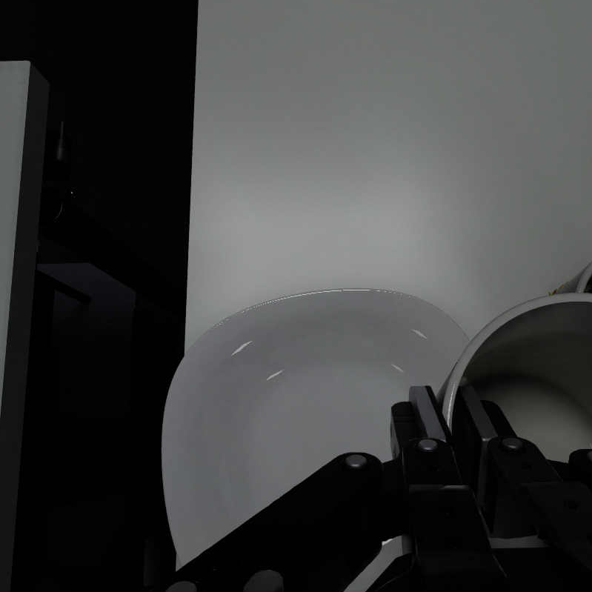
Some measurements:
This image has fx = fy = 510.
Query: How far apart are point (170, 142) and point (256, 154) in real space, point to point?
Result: roughly 94.7 cm
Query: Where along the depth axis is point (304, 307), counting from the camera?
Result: roughly 32.7 cm
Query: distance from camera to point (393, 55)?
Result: roughly 41.2 cm
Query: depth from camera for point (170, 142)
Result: roughly 128.2 cm
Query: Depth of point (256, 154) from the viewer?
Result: roughly 40.4 cm
